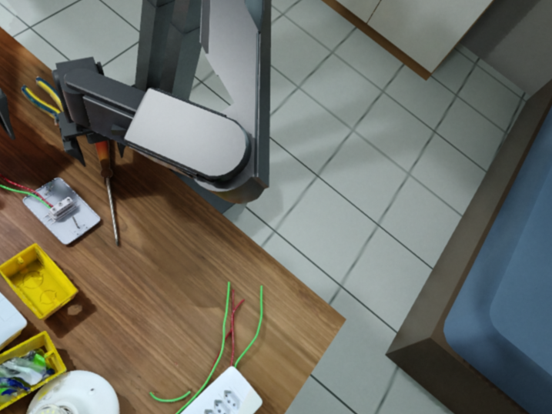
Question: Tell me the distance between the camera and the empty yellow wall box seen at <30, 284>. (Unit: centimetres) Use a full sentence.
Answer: Along the camera's viewing axis, the empty yellow wall box seen at <30, 284> is 79.2 centimeters out.

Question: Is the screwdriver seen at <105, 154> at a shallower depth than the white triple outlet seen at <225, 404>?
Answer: no

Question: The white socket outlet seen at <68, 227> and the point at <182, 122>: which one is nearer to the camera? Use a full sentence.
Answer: Looking at the white socket outlet seen at <68, 227> and the point at <182, 122>, what sits nearer the lens is the point at <182, 122>.

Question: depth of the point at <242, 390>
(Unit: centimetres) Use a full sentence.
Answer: The camera sees the point at <242, 390> at a depth of 77.8 centimeters.

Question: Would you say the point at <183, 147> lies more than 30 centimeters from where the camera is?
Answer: yes

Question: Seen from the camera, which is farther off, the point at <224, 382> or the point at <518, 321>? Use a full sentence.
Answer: Between the point at <224, 382> and the point at <518, 321>, the object deeper in the scene is the point at <518, 321>.

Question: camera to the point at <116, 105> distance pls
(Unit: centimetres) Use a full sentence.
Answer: Measured from the camera, the point at <116, 105> is 64.4 centimeters away.

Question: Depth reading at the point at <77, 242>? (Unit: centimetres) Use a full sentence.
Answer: From the lens, the point at <77, 242> is about 85.3 centimeters away.

